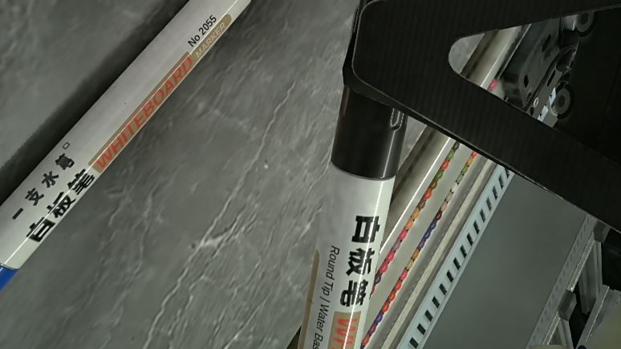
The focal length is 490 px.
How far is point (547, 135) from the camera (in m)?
0.09
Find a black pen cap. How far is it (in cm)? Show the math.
Pixel: (363, 145)
Edges: (362, 176), (376, 101)
Size in pixels = sqrt((376 - 362)^2 + (176 - 101)^2) = 76 px
Actual size: about 1.5 cm
Depth = focal length * actual size / size in pixels = 490 * 1.5 / 76 = 9.7 cm
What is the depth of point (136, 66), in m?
0.14
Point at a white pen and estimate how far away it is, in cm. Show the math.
Pixel: (332, 340)
Edges: (308, 286), (370, 299)
Size in pixels = sqrt((370 - 308)^2 + (299 - 286)^2) = 63 px
Actual size: about 1.4 cm
Depth = focal length * actual size / size in pixels = 490 * 1.4 / 63 = 10.9 cm
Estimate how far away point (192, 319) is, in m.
0.19
